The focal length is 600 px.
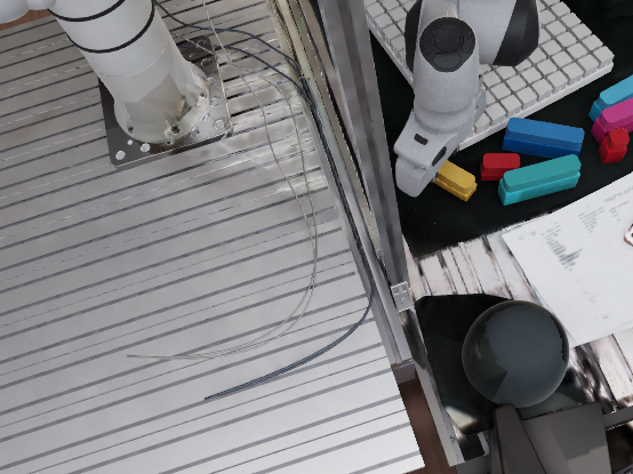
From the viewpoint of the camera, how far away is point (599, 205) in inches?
37.73

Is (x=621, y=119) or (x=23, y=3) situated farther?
(x=621, y=119)

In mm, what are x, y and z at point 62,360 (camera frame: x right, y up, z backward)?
(-386, -189, -930)

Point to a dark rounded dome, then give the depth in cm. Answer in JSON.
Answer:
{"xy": [481, 353], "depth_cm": 79.6}

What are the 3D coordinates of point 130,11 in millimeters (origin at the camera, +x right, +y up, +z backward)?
(-256, 311, -867)

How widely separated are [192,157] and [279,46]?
27.3 centimetres

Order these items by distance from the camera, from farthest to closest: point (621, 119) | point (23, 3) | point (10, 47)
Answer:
point (10, 47) → point (621, 119) → point (23, 3)

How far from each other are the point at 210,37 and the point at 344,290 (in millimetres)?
584

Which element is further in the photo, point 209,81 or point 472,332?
point 209,81

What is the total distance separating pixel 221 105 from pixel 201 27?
0.588 ft

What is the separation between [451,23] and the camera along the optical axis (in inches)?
29.35

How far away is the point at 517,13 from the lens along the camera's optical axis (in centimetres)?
78.0

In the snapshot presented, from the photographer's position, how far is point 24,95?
1.18m

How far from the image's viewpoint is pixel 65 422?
88.6 centimetres

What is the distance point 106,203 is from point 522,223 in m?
0.70

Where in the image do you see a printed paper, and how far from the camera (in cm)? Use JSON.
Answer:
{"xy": [573, 237], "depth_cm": 94.5}

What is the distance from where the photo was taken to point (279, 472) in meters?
0.80

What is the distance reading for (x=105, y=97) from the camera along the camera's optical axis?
112.7cm

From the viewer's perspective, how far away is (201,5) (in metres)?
1.21
